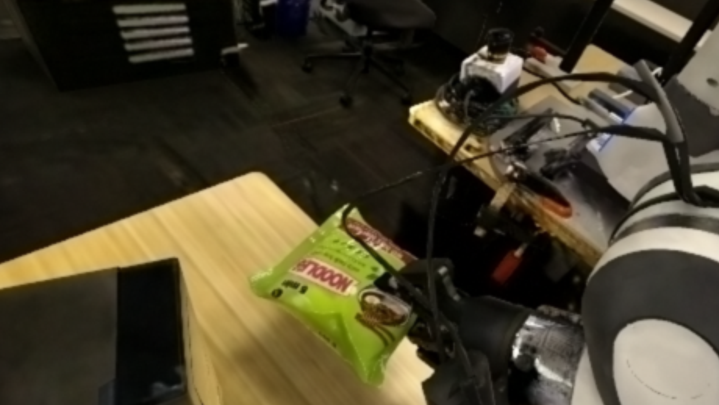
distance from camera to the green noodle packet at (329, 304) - 38.3cm
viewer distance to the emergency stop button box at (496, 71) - 50.1cm
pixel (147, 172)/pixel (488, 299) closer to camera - Pixel (488, 299)
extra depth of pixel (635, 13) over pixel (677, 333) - 104.5cm
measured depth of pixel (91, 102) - 177.9cm
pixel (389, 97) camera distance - 218.9cm
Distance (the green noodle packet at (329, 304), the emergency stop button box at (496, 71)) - 40.2cm
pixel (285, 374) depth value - 45.3cm
